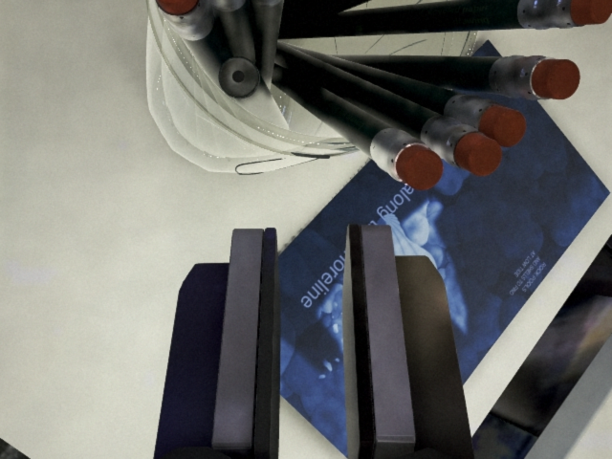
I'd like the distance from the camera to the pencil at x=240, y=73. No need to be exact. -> ~12 centimeters
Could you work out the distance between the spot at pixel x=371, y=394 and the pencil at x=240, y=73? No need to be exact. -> ~6 centimeters
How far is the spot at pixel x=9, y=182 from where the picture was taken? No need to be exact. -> ~26 centimeters
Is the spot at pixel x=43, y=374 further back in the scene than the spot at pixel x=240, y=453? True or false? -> True
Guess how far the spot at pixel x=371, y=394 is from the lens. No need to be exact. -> ~8 centimeters
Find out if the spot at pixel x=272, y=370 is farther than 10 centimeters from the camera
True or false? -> False
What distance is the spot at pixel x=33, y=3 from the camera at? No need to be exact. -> ~26 centimeters
